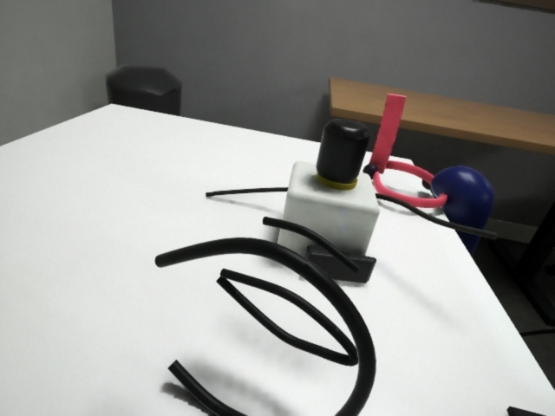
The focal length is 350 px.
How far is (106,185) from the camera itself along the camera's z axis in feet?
1.333

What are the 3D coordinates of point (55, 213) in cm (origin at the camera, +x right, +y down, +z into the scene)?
(-22.0, 0.6, 34.3)

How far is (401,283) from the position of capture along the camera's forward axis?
0.329 metres

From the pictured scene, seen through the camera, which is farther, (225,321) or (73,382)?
(225,321)

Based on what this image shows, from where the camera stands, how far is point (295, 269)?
128 millimetres

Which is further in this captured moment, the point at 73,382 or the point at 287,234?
the point at 287,234

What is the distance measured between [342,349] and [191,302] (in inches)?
4.71

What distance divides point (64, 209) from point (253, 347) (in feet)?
0.812

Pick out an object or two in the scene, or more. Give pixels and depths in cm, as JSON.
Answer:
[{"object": "black wires", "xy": [310, 276], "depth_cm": 12.6}]

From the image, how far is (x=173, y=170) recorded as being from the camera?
18.41 inches

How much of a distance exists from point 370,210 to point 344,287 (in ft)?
0.242

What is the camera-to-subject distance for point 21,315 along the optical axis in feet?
0.775

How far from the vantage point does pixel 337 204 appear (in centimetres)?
30.1

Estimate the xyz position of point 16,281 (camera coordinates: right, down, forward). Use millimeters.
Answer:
(-197, 55, 261)

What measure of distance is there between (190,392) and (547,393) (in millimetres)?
248

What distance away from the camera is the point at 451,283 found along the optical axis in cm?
34.1

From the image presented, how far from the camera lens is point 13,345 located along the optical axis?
0.710 feet
